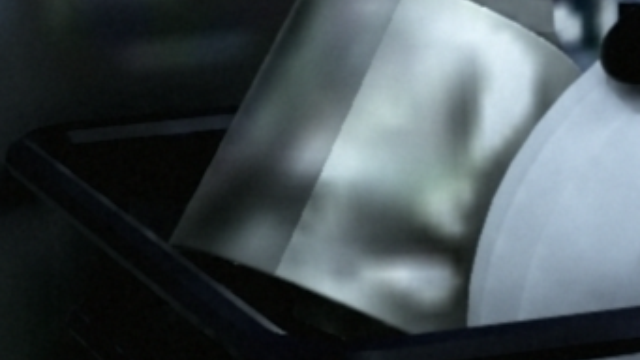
1. What is the distance between the camera and the black wire basket located at <631, 336> (mm)? Answer in JSON.
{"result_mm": 617}
2. From the surface at <466, 216>, how far is the black wire basket located at <631, 336> (mm)? Answer in JSON.
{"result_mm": 72}
3. please estimate depth for the surface at <586, 179>
(Unit: mm) Answer in JSON.
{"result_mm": 637}
4. closest to cam between the surface at <124, 257> and the surface at <12, 149>? Answer in JSON.
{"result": "surface at <124, 257>"}
5. distance camera the surface at <380, 124>
(Unit: mm) Answer in JSON.
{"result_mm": 675}
